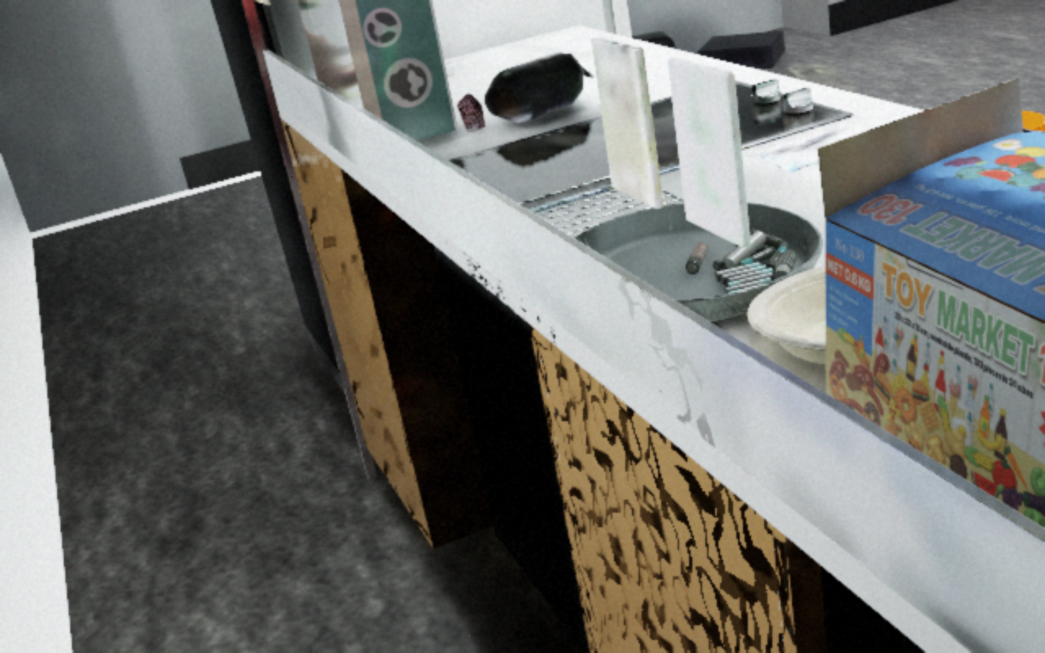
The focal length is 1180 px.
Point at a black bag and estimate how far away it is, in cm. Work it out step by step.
Location: (551, 85)
Endpoints: (529, 60), (547, 112)
Span in pixels = √((547 − 529)² + (112 − 60)²) = 55 px
Physical span ≈ 8.4 cm
Depth = focal length × physical span / span in pixels = 1180 × 8.4 / 55 = 180.2 cm
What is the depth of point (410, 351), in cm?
202.5
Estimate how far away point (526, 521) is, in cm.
186.0
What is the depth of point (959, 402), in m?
0.719
